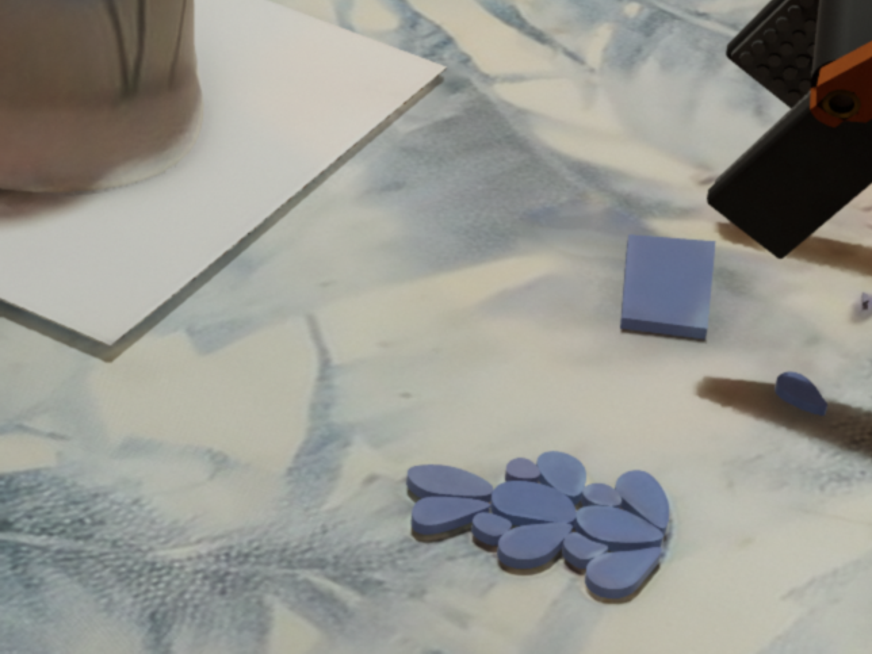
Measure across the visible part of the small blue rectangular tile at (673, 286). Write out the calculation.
True size: about 2.0 cm
Opposite edges: (624, 282), (710, 290)
Apparent size = sqrt((710 - 624)^2 + (290 - 282)^2) = 86 px
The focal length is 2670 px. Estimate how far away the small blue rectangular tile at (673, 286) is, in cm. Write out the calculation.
Depth = focal length * true size / apparent size = 2670 * 2.0 / 86 = 62.1 cm
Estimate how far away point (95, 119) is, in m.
0.607
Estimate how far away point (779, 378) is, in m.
0.584
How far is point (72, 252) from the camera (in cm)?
59.0
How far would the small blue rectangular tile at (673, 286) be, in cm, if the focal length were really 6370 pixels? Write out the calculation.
Depth = focal length * true size / apparent size = 6370 * 2.0 / 86 = 148.1 cm
